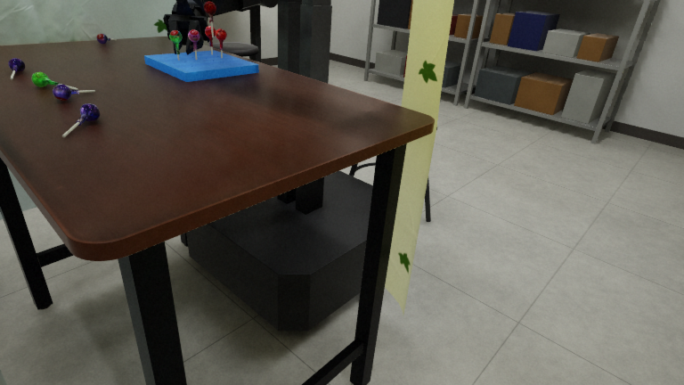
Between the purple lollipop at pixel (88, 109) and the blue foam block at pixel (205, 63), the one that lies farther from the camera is the blue foam block.
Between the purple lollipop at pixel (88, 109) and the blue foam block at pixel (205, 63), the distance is 14.6 in.
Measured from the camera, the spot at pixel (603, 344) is 51.0 in away.
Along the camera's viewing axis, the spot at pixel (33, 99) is 27.3 in out.
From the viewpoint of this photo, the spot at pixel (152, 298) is 19.1 in away.
